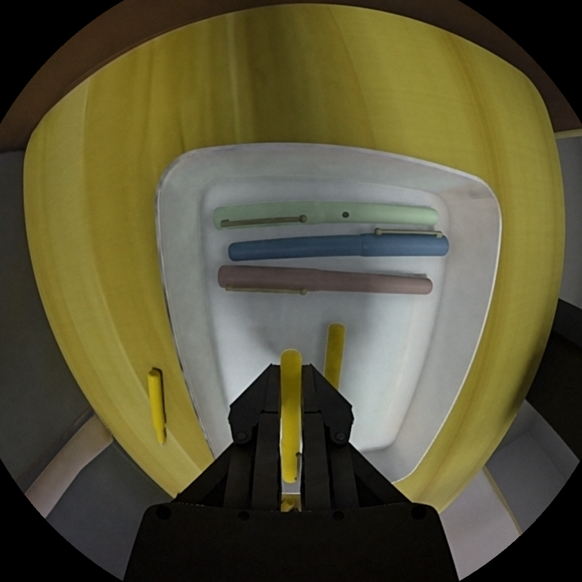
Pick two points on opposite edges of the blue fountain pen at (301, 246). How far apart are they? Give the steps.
True size ≈ 7.7 cm
Edges: (227, 250), (361, 244)
Size in the image = sqrt((361 - 227)^2 + (250 - 244)^2) = 134 px
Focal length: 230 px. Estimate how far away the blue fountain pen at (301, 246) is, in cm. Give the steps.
Distance = focal length * true size / size in the image = 230 * 7.7 / 134 = 13.2 cm
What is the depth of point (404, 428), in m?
0.182
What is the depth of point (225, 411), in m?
0.179
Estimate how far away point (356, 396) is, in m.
0.177
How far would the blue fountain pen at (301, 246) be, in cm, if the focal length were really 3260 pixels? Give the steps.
Distance = focal length * true size / size in the image = 3260 * 7.7 / 134 = 187.3 cm
